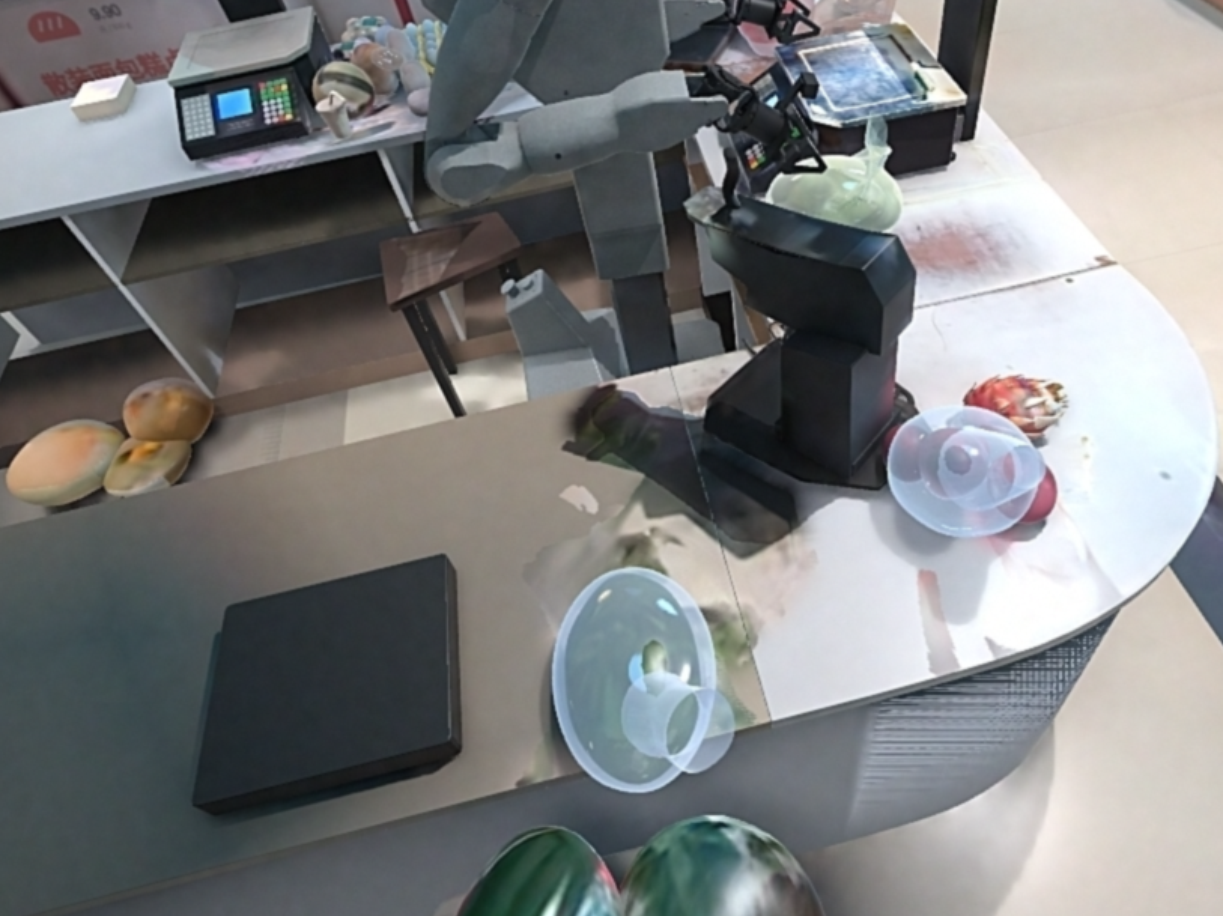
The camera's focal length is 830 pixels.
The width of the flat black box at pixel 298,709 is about 1 ft.
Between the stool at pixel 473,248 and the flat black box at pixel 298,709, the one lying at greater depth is the stool.
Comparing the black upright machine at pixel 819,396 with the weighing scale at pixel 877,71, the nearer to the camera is the black upright machine.
